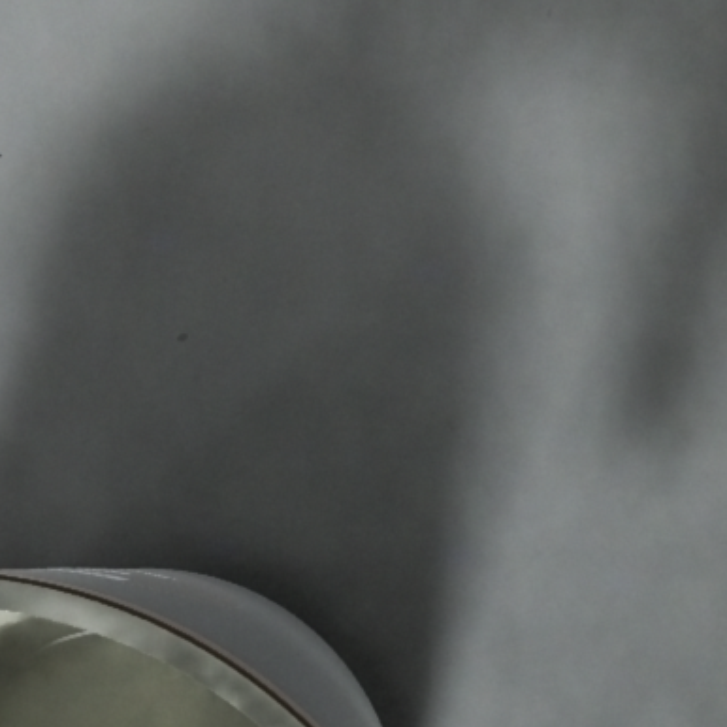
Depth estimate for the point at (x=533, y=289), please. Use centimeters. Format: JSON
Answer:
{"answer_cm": 17.4}
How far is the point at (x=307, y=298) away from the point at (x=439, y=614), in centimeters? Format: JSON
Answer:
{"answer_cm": 6.2}
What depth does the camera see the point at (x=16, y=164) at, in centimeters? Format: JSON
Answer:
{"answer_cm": 17.7}
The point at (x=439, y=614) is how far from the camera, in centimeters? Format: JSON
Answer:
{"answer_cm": 16.1}
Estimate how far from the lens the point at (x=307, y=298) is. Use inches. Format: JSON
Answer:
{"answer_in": 6.8}
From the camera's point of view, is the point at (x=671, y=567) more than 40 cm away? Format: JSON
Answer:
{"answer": false}
